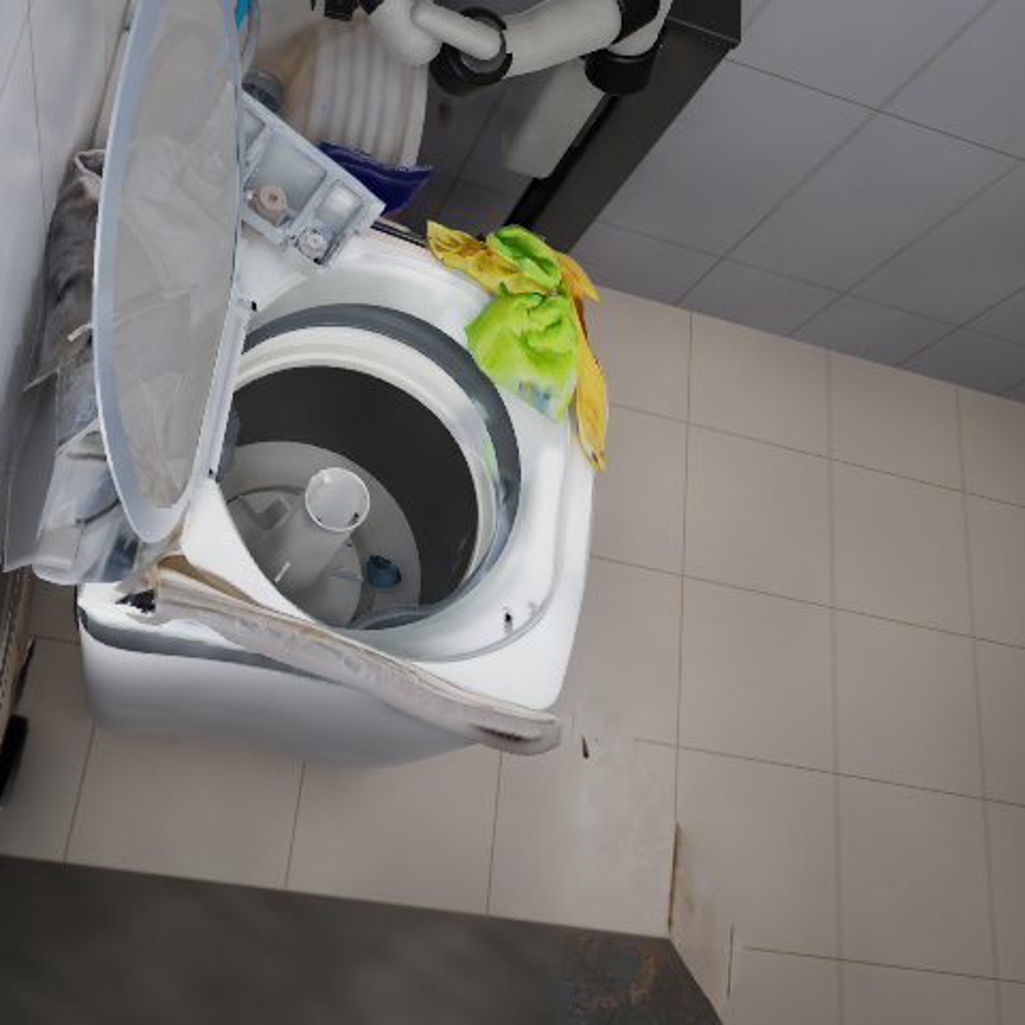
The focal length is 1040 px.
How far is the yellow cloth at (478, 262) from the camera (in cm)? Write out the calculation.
Actual size ≈ 17.3 cm
Edges: (427, 234), (533, 292)
Size in pixels = √((533 − 427)² + (292 − 234)²) = 121 px
Distance = focal length × actual size / size in pixels = 1040 × 17.3 / 121 = 148.7 cm
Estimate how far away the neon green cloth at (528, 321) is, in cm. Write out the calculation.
Actual size ≈ 14.4 cm
Edges: (481, 309), (578, 334)
Size in pixels = √((578 − 481)² + (334 − 309)²) = 100 px
Distance = focal length × actual size / size in pixels = 1040 × 14.4 / 100 = 149.8 cm
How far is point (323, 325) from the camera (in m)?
1.59
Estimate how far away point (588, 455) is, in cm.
155.2
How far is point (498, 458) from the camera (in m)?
1.60
